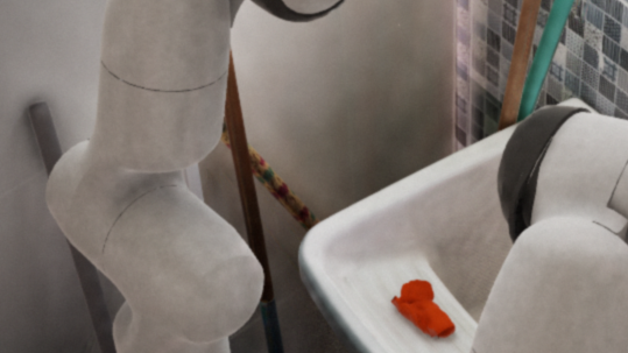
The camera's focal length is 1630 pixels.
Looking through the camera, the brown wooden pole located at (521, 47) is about 2.02 meters away.
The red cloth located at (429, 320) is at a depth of 1.94 meters.
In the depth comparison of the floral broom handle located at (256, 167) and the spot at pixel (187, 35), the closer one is the spot at pixel (187, 35).
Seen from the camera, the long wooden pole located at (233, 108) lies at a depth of 2.01 meters.
